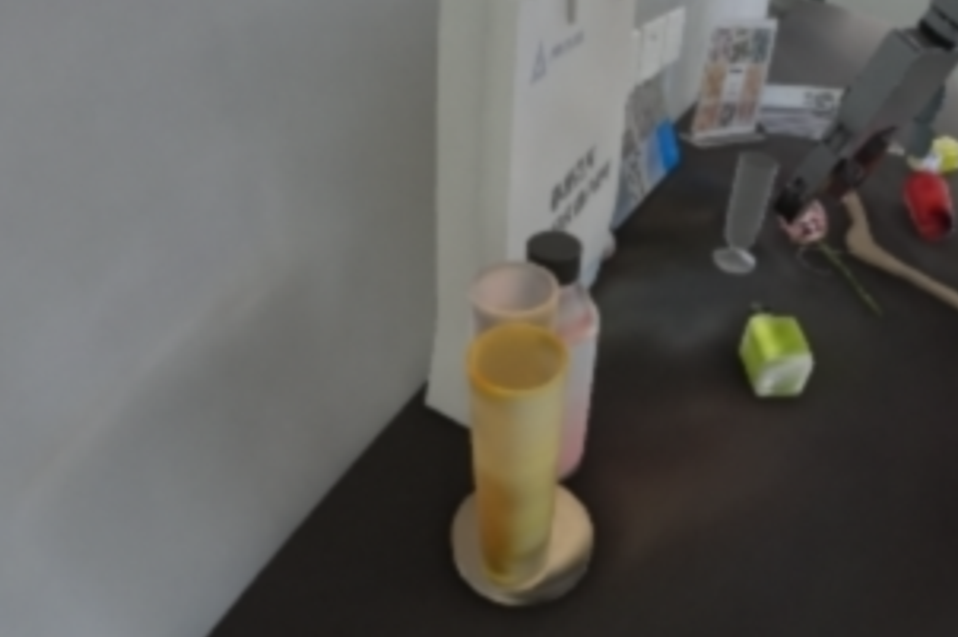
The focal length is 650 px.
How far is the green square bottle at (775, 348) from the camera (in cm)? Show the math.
Actual size ≈ 7.7 cm
Edges: (775, 317), (775, 395)
Apparent size = 395 − 317 = 78 px
Distance = focal length × actual size ÷ apparent size = 650 × 7.7 ÷ 78 = 64.2 cm
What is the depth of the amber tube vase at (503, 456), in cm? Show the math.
Actual size ≈ 4.5 cm
Edges: (473, 456), (557, 456)
Apparent size = 557 − 473 = 84 px
Distance = focal length × actual size ÷ apparent size = 650 × 4.5 ÷ 84 = 34.8 cm
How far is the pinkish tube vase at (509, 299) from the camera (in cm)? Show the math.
Actual size ≈ 4.7 cm
Edges: (469, 299), (557, 299)
Apparent size = 557 − 469 = 88 px
Distance = focal length × actual size ÷ apparent size = 650 × 4.7 ÷ 88 = 34.7 cm
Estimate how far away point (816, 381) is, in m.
0.63
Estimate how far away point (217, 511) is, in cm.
39.8
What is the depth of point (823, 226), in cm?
77.8
